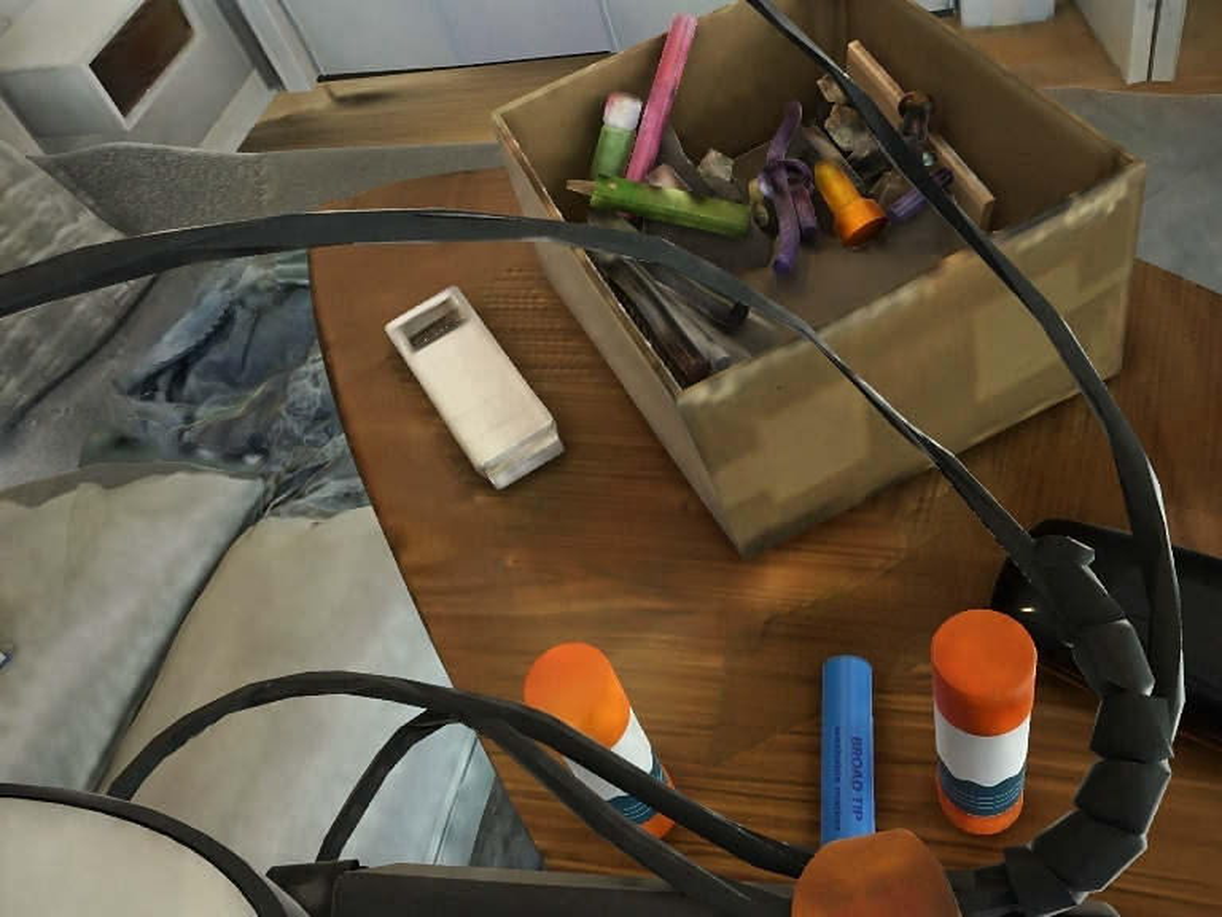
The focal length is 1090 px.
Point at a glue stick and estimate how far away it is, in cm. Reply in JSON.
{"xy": [974, 798], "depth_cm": 35.0}
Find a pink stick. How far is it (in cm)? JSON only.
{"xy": [672, 62], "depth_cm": 53.5}
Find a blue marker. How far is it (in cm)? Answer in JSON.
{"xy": [837, 760], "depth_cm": 38.4}
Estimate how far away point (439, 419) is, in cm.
56.9
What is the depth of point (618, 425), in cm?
53.5
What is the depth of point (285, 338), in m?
1.384
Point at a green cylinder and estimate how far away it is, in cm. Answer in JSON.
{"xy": [626, 199], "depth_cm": 51.4}
